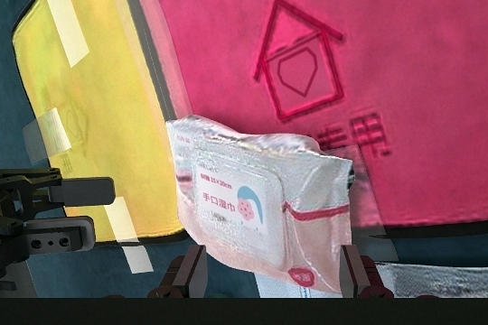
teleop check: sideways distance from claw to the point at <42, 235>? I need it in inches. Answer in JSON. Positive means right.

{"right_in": -5.6}

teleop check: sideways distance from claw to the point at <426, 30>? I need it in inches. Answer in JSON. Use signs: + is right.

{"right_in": 2.9}

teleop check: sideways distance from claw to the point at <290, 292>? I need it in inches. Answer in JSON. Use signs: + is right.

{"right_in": 0.4}

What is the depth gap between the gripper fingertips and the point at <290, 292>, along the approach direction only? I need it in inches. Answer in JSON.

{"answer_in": 3.7}

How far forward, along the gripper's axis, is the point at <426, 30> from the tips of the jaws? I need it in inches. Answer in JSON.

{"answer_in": 1.4}

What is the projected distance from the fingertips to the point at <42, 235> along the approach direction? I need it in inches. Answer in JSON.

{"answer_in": 2.2}

